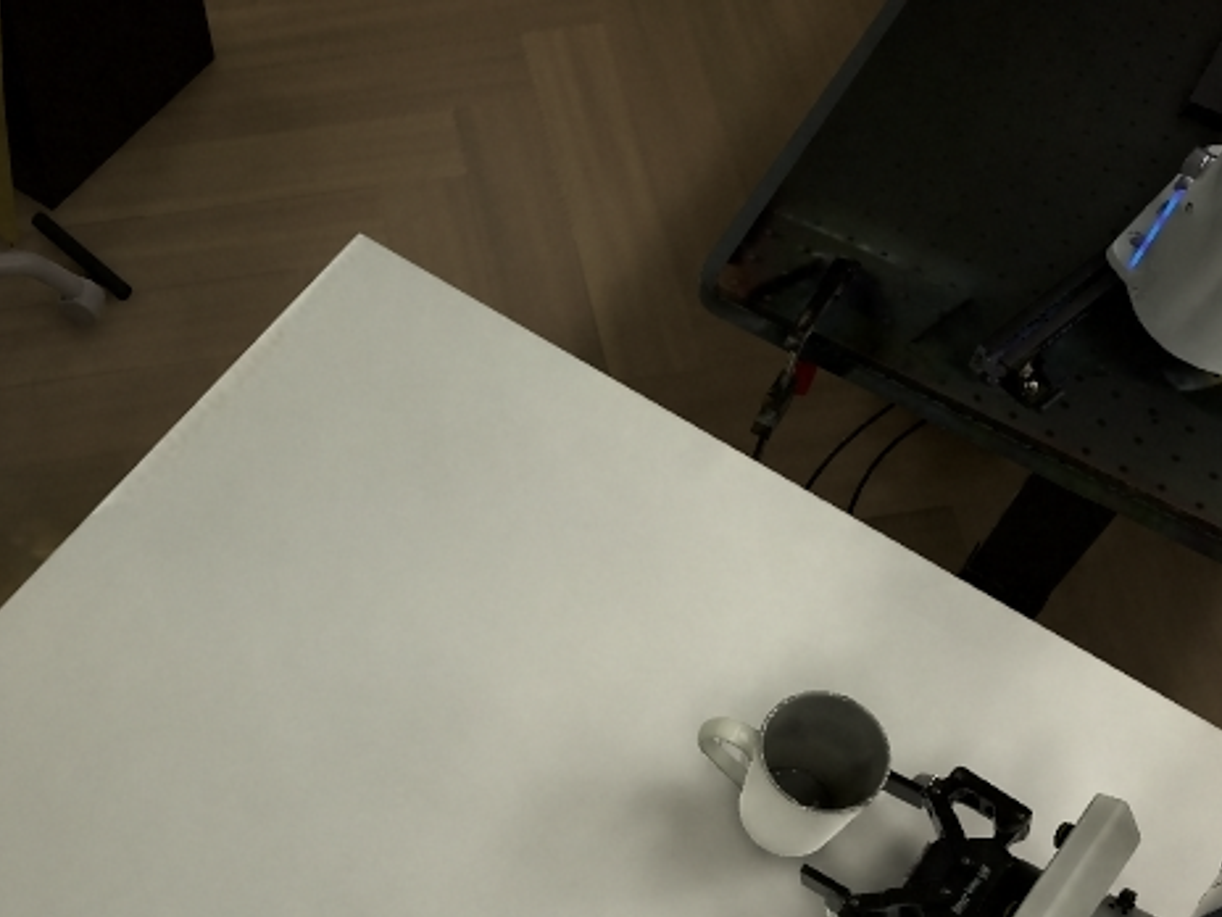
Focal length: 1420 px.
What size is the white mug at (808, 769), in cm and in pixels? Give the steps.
Real size ≈ 8.9 cm
Opposite edges: (774, 708), (842, 829)
Apparent size = sqrt((842 - 774)^2 + (829 - 708)^2) = 139 px
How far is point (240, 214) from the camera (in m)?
2.203
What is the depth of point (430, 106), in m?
2.297
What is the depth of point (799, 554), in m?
1.121
